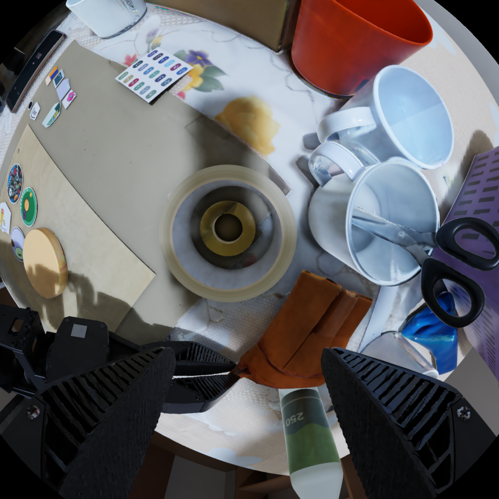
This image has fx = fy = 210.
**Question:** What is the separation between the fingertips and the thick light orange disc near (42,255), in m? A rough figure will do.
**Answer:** About 0.27 meters

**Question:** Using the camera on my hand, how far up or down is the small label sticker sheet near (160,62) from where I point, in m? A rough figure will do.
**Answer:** Up 0.22 meters

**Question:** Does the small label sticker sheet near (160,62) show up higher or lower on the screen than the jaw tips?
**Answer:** Higher

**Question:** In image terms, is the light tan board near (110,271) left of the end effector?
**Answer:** Yes

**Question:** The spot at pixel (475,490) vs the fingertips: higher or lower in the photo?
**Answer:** Lower

